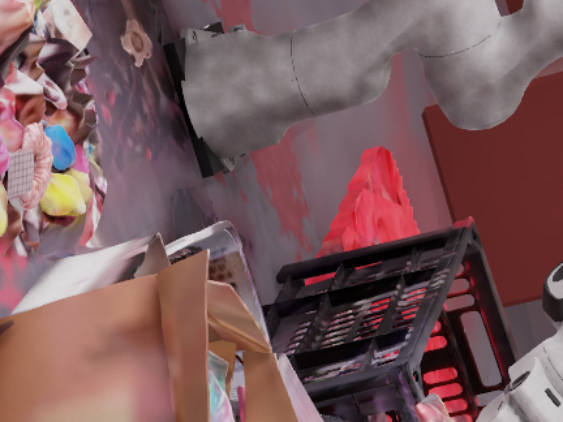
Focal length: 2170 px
Query: Please tell me the depth of the point at (37,339) as seen from the camera.
A. 3.02m
B. 1.94m
C. 7.28m
D. 4.69m
Result: B
Query: Estimate how far the point at (37,339) lies from the point at (452,78) in the physical scene.
A. 0.81m
B. 1.50m
C. 2.76m
D. 0.44m
Result: A
Query: How far away from the viewer does the point at (0,9) sit?
A. 4.31m
B. 0.43m
C. 0.93m
D. 2.01m
Result: D
Query: Tell me how far into the scene the point at (452,78) sits, measured from the camera.
A. 2.58m
B. 1.74m
Result: A
